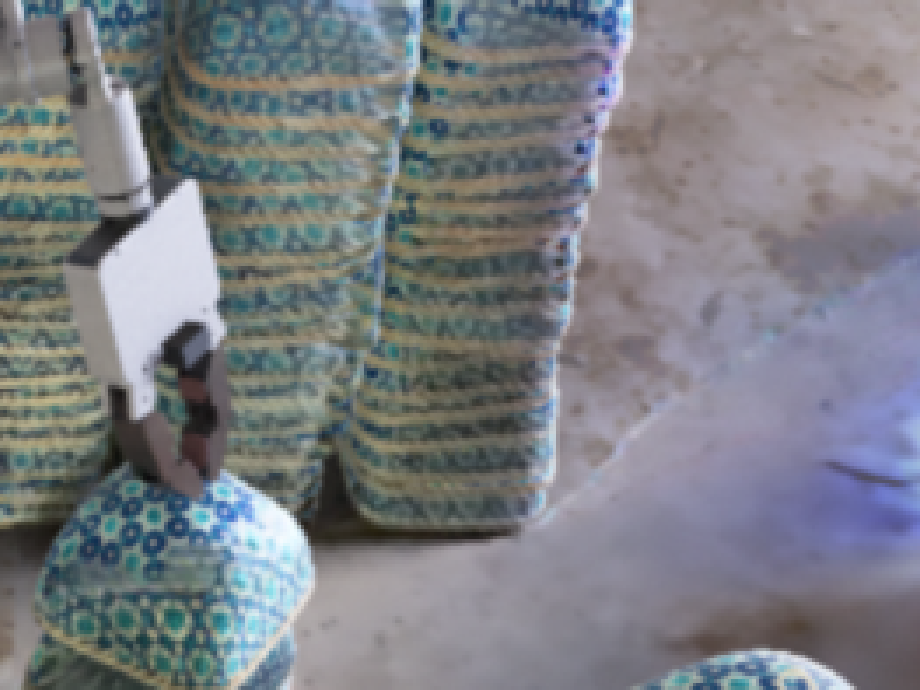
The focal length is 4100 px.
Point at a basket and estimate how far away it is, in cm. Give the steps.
Position in the image: (222, 562)
Edges: (70, 520), (286, 628)
Size in the image = sqrt((286 - 70)**2 + (628 - 520)**2) = 241 px
Real size ~ 22.1 cm
Distance = focal length * real size / size in the image = 4100 * 22.1 / 241 = 376.0 cm
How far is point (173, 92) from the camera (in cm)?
377.0
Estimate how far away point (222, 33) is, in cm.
369.5
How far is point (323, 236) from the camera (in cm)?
386.6
